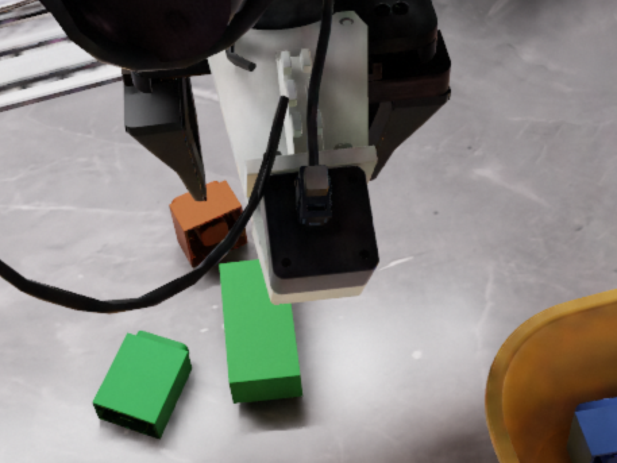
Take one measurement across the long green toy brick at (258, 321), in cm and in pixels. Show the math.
Actual size ≈ 6.6 cm
Edge pixels: (251, 260), (267, 399)
Size in pixels = sqrt((267 - 251)^2 + (399 - 260)^2) = 140 px
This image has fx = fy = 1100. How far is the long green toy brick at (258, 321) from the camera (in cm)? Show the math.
Distance from the camera = focal length * actual size / size in pixels = 1100 * 6.6 / 140 = 51.9 cm
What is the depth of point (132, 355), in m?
0.514
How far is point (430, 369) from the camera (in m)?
0.506
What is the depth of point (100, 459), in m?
0.498
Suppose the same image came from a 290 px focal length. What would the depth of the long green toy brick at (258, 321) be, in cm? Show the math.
Distance from the camera = focal length * actual size / size in pixels = 290 * 6.6 / 140 = 13.7 cm
